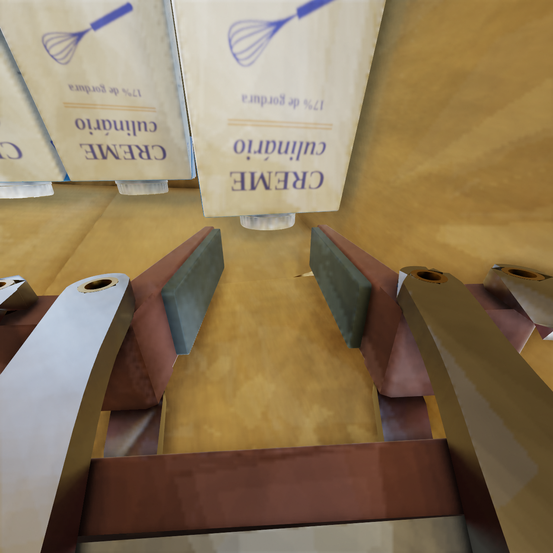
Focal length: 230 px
**hey which is further back, point (533, 209) or point (169, 39)**
Point (169, 39).

**Compare the depth of point (422, 230) and point (170, 542). Which is farther?**
Point (422, 230).

**From the camera, how far is point (269, 318)? Measure in centimetres.**
10cm.

